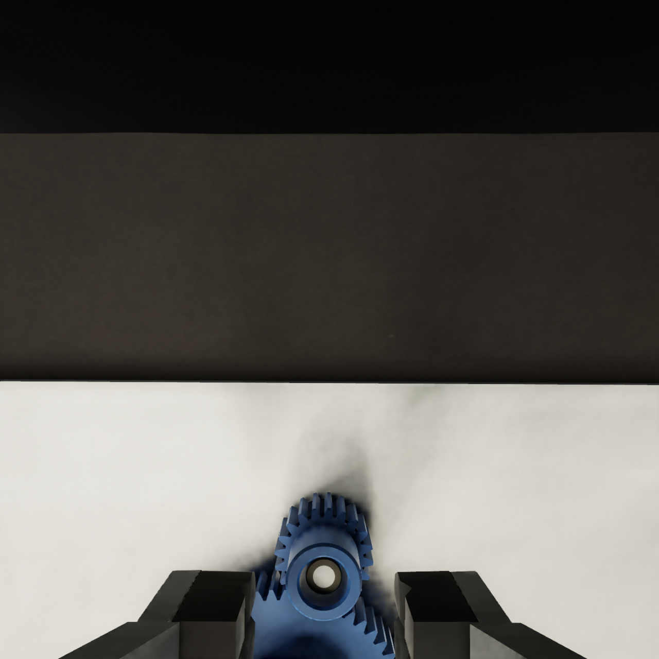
In this photo, of the small blue gear near (352, 542) and the point at (87, 179), the one closer to the camera is the small blue gear near (352, 542).
The estimated distance from the small blue gear near (352, 542) to the point at (188, 482) is 4.3 centimetres.
Looking through the camera, the point at (96, 228) is about 11.5 centimetres away.
The distance from the camera to the point at (359, 409) comes out to 10.8 centimetres.
Measured from the camera, the point at (140, 408) is 10.7 centimetres away.
